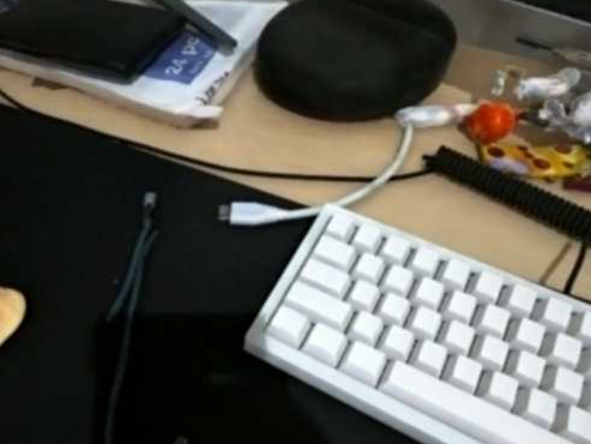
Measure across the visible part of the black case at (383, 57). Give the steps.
Physical size ≈ 18.5 cm
Endpoints: (255, 57), (453, 57)
Apparent size = 453 - 255 = 198 px
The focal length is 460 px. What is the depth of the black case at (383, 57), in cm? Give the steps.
Depth = focal length × physical size / apparent size = 460 × 18.5 / 198 = 43.0 cm
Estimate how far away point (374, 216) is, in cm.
36.8
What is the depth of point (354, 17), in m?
0.451
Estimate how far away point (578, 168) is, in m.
0.393
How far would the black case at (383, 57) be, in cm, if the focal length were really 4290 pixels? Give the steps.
Depth = focal length × physical size / apparent size = 4290 × 18.5 / 198 = 400.8 cm
